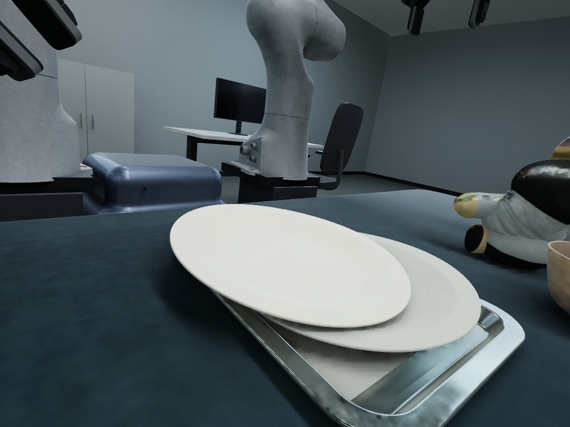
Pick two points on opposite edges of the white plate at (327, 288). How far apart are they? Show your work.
True size ~ 19.0 cm
Opposite edges: (169, 233), (410, 297)
Size in pixels = sqrt((410 - 169)**2 + (297 - 233)**2) = 249 px
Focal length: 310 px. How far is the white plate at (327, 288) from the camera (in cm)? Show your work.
Depth = focal length * true size / size in pixels = 310 * 19.0 / 249 = 23.7 cm
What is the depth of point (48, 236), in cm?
30.2
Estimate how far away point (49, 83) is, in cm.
42.7
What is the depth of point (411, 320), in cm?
21.4
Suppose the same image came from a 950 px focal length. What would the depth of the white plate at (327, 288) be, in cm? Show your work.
Depth = focal length * true size / size in pixels = 950 * 19.0 / 249 = 72.5 cm
